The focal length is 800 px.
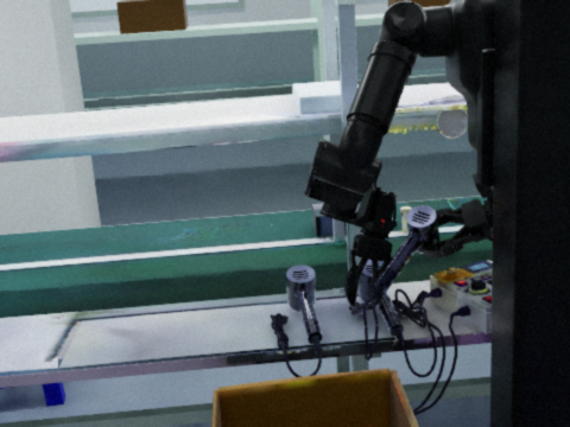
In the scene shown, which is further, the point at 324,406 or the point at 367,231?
the point at 367,231

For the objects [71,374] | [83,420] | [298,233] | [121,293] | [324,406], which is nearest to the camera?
[324,406]

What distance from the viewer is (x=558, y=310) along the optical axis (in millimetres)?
1495

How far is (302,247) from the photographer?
2436 mm

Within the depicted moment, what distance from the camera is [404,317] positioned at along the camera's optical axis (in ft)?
6.21

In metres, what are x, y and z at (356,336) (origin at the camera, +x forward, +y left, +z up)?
(1.816, -0.164, -0.280)

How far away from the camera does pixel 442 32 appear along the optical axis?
5.140 ft

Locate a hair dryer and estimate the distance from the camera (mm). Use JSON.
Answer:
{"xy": [423, 235], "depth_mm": 1813}

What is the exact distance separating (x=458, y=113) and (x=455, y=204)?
81.2 centimetres

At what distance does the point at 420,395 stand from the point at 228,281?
0.69 metres

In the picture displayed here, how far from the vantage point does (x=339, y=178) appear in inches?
60.22

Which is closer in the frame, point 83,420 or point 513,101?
point 513,101

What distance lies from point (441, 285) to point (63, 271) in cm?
112.9

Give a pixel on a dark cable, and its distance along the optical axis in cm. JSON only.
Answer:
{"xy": [417, 313], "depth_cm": 184.8}

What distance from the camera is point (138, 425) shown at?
235.5 cm

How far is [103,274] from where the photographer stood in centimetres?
232.4

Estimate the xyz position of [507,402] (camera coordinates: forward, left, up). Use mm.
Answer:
(1591, -446, -379)

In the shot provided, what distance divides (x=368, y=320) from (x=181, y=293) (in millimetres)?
544

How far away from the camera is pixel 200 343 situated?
1.83 metres
